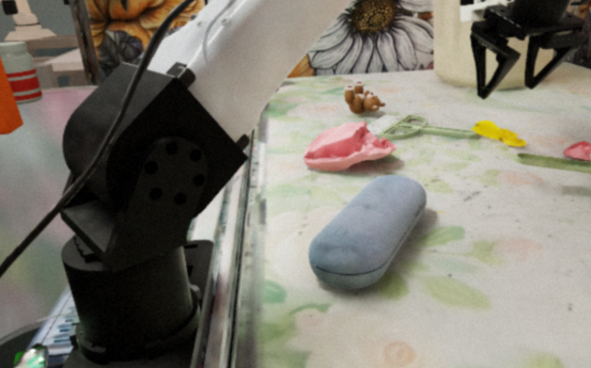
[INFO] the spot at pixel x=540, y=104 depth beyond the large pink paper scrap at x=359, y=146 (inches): 8.6
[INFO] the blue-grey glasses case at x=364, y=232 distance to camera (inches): 15.0
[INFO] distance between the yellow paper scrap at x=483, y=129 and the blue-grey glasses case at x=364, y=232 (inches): 14.8
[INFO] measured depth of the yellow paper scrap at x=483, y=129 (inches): 26.6
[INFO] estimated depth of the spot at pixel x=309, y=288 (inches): 15.0
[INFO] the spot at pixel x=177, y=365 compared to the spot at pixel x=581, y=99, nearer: spot at pixel x=177, y=365
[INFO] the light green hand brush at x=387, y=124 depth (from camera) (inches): 29.4
